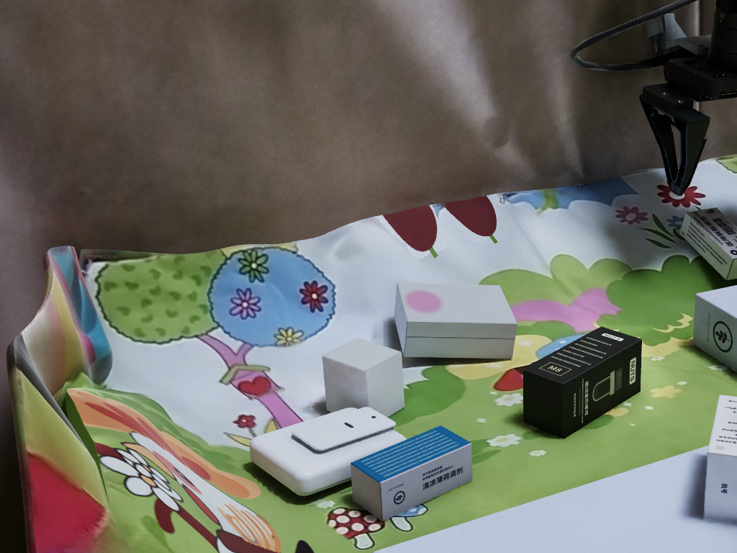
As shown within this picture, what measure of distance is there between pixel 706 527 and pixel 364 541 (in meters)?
0.181

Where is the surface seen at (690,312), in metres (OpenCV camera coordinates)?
(0.252, 0.028, 0.862)

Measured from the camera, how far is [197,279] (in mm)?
837

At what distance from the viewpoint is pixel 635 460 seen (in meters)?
0.663

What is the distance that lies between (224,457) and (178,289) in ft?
0.602

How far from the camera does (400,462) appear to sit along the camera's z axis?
0.627m

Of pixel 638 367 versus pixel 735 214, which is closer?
pixel 638 367

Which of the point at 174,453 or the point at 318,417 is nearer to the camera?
the point at 174,453

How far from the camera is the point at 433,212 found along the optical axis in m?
0.921

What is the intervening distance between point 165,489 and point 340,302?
35.9 cm

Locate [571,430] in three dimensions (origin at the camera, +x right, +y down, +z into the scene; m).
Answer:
(0.128, 0.097, 0.694)

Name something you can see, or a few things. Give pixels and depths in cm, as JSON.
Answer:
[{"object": "white rounded slab", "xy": [320, 445], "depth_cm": 65.3}, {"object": "black box", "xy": [566, 376], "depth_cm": 68.4}, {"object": "white flat box", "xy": [424, 330], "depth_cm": 78.3}]

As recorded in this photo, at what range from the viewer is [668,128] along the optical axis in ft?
2.901

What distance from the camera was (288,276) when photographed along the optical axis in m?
0.861

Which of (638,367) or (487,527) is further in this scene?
(638,367)

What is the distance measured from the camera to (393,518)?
620 mm

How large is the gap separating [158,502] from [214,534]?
1.36 inches

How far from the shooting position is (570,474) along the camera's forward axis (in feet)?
2.142
